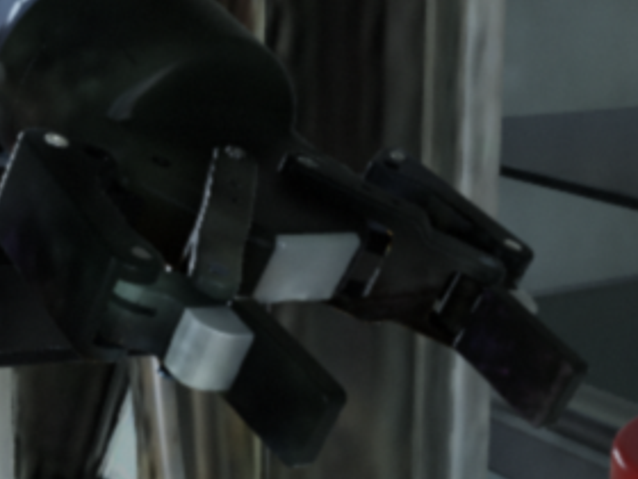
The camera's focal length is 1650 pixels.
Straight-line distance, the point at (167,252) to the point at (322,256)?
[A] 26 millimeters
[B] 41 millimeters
[B] 41 millimeters
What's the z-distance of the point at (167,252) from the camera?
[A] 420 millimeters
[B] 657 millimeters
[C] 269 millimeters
[A] 420 millimeters
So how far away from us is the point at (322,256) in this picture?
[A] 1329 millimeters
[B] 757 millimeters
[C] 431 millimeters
[C] 431 millimeters
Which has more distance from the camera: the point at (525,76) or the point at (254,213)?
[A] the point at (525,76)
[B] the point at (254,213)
[A] the point at (525,76)
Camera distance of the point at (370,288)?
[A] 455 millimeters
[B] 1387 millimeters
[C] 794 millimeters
[A] 455 millimeters
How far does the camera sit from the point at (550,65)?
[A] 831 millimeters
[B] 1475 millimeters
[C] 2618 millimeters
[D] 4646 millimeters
[B] 1475 millimeters
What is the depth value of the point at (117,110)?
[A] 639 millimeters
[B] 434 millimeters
[B] 434 millimeters
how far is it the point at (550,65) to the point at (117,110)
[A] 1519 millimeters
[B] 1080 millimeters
[B] 1080 millimeters
